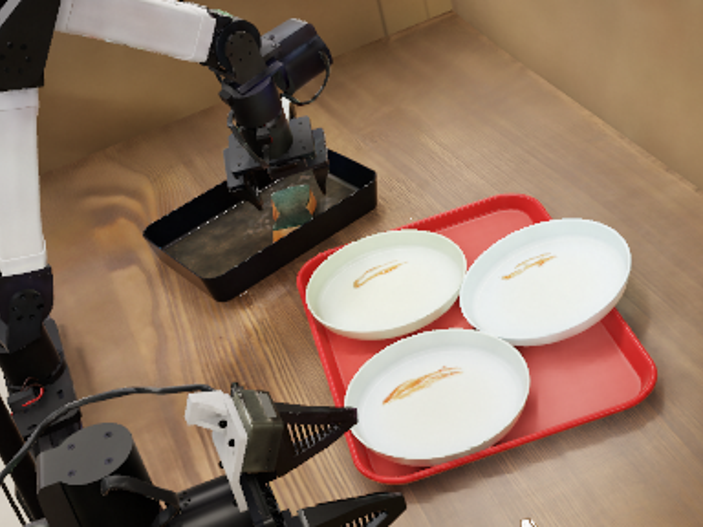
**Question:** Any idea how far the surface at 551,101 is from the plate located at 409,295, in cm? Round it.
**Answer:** 43

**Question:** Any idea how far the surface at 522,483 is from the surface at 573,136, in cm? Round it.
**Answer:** 60

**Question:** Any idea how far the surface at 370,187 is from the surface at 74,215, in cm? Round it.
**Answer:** 47

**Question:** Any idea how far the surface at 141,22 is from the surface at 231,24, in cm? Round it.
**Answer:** 10

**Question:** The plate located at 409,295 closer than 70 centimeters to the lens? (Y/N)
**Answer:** N

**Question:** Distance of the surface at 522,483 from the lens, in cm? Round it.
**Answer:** 107

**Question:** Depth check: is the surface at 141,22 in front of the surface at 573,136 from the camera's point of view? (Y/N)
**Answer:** Y

